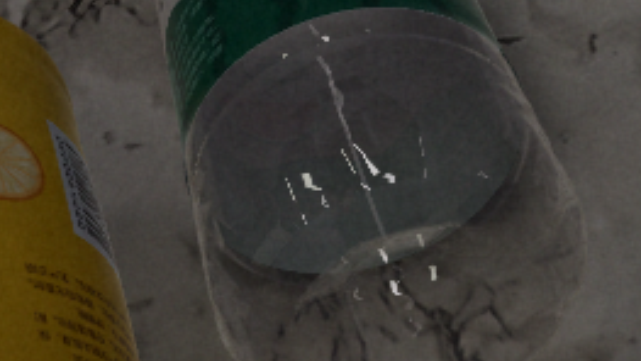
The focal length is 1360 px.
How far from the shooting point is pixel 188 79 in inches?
9.58

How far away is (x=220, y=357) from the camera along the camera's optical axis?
0.267 m

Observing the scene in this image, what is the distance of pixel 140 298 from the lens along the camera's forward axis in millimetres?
283

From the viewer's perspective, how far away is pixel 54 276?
0.218 meters

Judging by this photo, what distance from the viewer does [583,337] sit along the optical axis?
249mm

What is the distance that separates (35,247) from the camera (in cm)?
22.0

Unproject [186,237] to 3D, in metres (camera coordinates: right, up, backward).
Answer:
(-0.029, -0.012, -0.292)

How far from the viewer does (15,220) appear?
0.222m

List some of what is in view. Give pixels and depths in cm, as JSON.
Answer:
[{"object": "clear plastic bottle", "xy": [383, 232], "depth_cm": 20.3}]

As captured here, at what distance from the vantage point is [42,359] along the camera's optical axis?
0.668 feet

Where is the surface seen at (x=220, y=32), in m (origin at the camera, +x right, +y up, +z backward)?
(-0.018, 0.026, -0.238)
